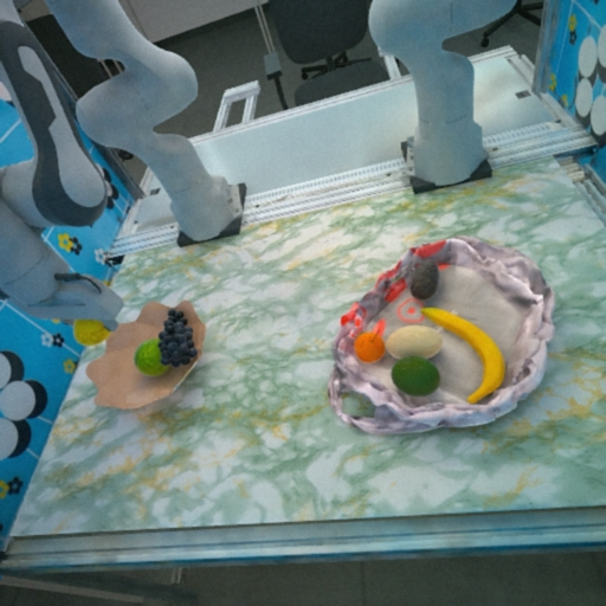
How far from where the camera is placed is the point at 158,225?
118.5 centimetres

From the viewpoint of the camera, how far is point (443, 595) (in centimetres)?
108.1

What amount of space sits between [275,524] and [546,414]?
42.0 centimetres

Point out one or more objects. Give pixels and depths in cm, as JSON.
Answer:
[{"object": "beige fruit", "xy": [410, 336], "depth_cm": 64.5}, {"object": "dark grapes", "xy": [173, 341], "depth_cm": 77.3}, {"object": "deep green fruit", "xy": [413, 378], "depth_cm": 61.1}, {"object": "yellow lemon", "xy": [94, 331], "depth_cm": 68.2}, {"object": "bright green fruit", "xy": [146, 358], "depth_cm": 77.3}, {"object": "yellow banana", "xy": [462, 326], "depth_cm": 67.1}]

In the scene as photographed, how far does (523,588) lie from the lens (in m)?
1.045

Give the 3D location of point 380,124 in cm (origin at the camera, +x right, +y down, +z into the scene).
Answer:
(22.6, -51.9, 118.8)

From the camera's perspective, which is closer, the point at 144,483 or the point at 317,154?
the point at 144,483

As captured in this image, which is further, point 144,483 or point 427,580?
point 427,580

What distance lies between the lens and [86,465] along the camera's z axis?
2.428 feet

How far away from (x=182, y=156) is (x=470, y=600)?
4.304 ft

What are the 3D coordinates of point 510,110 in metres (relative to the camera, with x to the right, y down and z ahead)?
(0.536, -0.496, 1.052)

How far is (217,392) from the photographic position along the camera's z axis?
2.496 feet

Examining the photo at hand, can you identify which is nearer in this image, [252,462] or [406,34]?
[252,462]

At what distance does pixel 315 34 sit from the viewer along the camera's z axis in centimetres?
207.1

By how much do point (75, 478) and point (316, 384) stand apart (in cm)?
46.5

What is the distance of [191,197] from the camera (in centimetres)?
96.9

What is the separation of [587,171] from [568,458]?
0.707 m

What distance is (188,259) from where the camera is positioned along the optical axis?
1.043 metres
